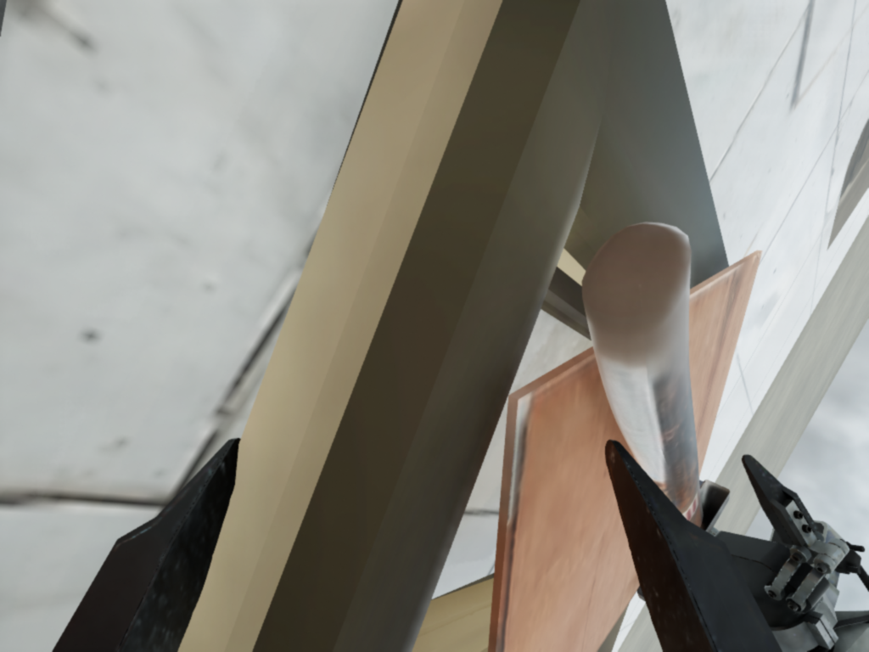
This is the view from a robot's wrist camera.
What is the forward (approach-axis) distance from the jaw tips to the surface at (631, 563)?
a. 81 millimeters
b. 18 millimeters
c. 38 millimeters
c

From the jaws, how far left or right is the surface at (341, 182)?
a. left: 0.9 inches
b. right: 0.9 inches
a

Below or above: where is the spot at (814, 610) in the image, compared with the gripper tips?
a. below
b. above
a

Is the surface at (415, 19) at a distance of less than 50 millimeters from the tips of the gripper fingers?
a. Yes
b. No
b

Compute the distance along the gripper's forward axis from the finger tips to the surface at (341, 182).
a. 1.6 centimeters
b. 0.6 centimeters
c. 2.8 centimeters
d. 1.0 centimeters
c

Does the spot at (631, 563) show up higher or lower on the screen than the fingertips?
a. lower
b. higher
a

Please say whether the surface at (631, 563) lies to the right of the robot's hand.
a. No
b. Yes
b

